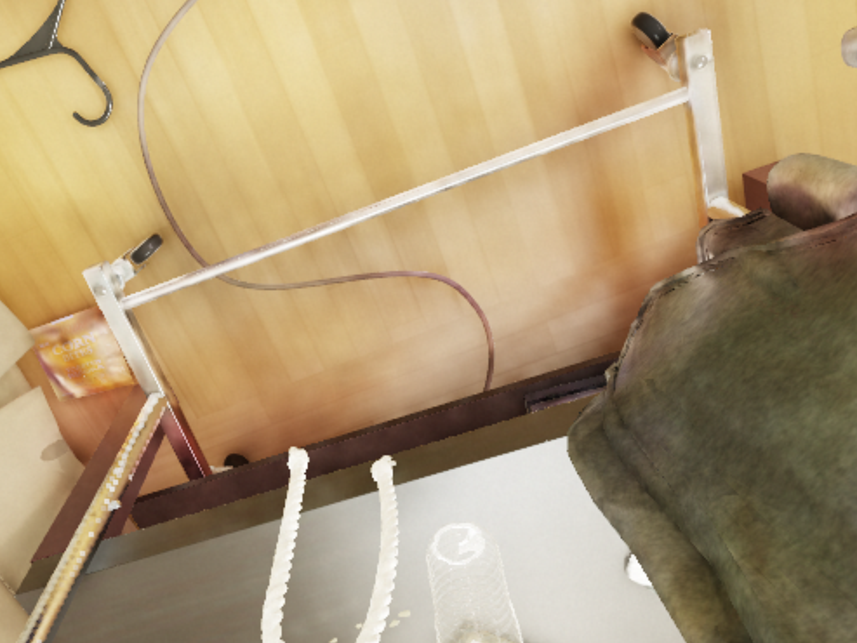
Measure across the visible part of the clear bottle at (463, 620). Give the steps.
Actual size ~ 5.9 cm
Opposite edges: (434, 624), (514, 614)
Size in pixels = sqrt((514 - 434)**2 + (624 - 614)**2) = 81 px
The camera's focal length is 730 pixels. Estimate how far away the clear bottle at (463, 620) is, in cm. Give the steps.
Distance from the camera = focal length * actual size / size in pixels = 730 * 5.9 / 81 = 53.2 cm
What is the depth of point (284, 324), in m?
1.033
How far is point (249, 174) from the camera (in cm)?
93.6
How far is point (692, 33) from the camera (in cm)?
75.0
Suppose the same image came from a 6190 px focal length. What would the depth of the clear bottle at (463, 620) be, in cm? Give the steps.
Distance from the camera = focal length * actual size / size in pixels = 6190 * 5.9 / 81 = 450.9 cm
